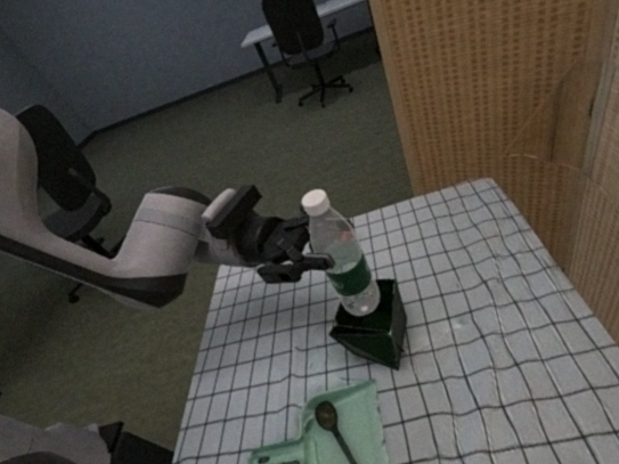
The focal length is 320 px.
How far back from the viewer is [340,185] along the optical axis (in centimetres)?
222.7

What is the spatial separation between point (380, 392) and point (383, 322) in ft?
0.396

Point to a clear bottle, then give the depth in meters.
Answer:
(361, 287), 0.463 meters

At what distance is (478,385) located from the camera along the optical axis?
493 millimetres

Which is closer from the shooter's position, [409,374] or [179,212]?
[179,212]

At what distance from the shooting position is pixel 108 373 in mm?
1855

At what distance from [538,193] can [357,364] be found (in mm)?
798

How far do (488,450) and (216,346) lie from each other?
0.534m

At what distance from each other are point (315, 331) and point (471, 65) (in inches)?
29.54

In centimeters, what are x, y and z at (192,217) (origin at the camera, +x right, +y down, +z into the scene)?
(-17.3, -2.7, 51.2)

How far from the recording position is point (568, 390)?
1.453ft

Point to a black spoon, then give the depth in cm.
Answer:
[325, 407], 56.0 cm

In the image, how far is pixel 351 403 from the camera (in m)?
0.554

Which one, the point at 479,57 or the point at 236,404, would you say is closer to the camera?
the point at 236,404

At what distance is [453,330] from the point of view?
562mm

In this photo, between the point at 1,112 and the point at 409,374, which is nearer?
the point at 1,112

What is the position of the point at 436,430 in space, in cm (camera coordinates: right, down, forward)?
(18.6, 28.1, 48.2)

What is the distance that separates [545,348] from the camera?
48.6 cm

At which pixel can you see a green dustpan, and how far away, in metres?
(355, 424), 0.531 metres

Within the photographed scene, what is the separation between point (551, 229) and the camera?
39.76 inches
